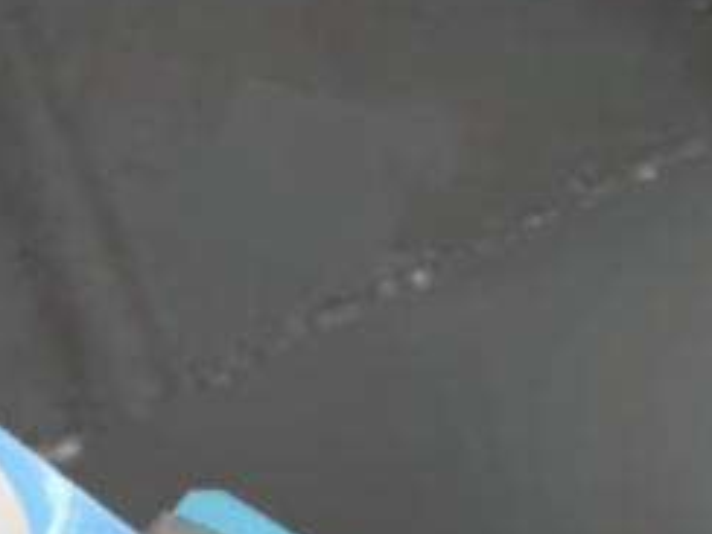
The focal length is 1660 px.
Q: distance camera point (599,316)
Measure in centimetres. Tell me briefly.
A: Point (599,316) appears at a camera distance of 43.5 cm.
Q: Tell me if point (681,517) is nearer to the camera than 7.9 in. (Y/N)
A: N
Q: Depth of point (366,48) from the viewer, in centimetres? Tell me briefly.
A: Point (366,48) is at a depth of 46.2 cm.
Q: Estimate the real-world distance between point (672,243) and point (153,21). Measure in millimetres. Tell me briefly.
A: The 3D distance between point (672,243) and point (153,21) comes to 154 mm.
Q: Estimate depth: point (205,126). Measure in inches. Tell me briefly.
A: From where the picture was taken, point (205,126) is about 17.5 in away.
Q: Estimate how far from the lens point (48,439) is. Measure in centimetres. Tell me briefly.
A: In this image, the depth of point (48,439) is roughly 39.9 cm.
